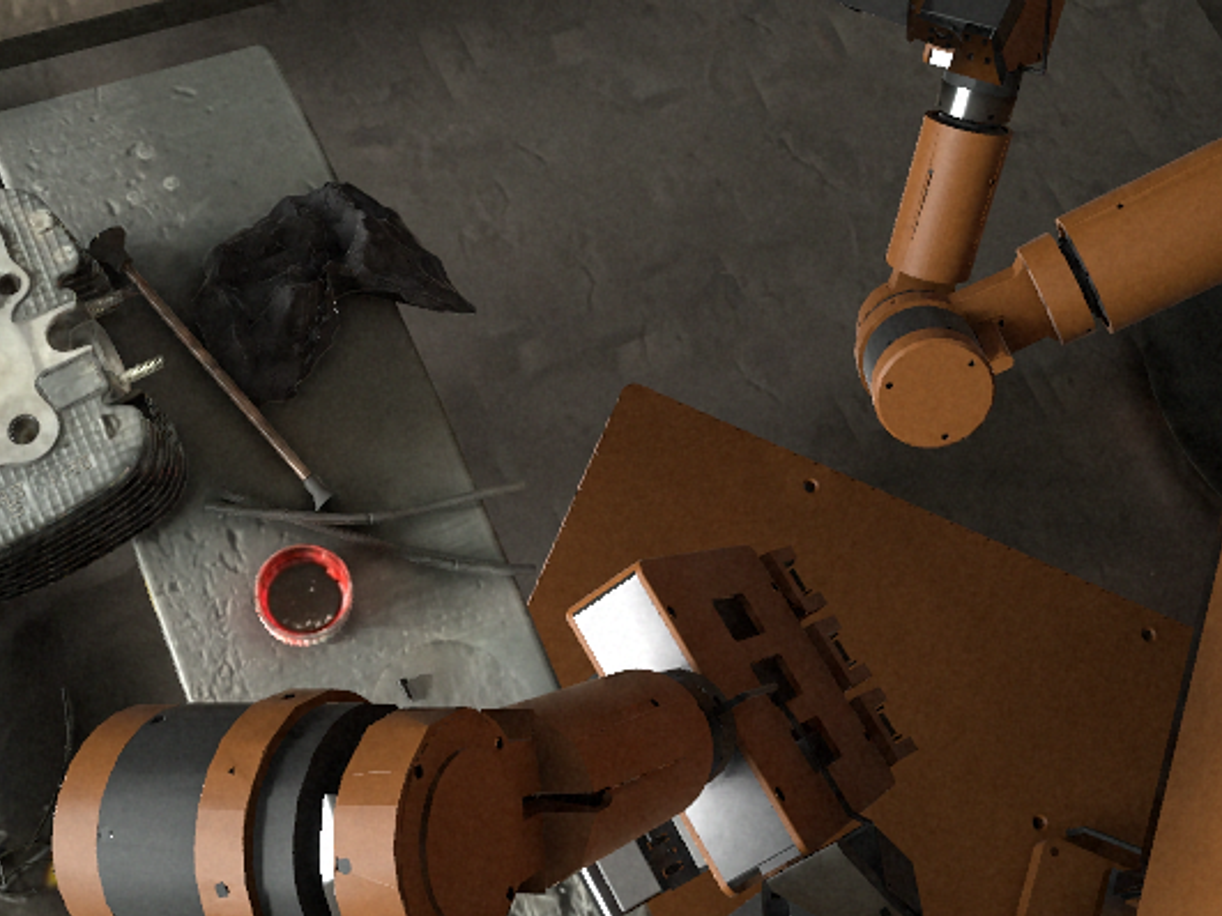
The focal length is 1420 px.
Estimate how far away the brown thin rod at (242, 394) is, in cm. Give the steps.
True size ≈ 19.1 cm
Edges: (99, 232), (335, 500)
Apparent size = √((335 - 99)² + (500 - 232)²) = 357 px
Distance = focal length · true size / apparent size = 1420 · 19.1 / 357 = 76.0 cm
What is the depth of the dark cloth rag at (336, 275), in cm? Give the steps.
True size ≈ 12.7 cm
Edges: (204, 336), (418, 238)
Apparent size = √((418 - 204)² + (336 - 238)²) = 235 px
Distance = focal length · true size / apparent size = 1420 · 12.7 / 235 = 76.7 cm
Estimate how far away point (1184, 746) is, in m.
0.450
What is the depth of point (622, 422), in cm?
110.5
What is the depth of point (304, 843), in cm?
33.7
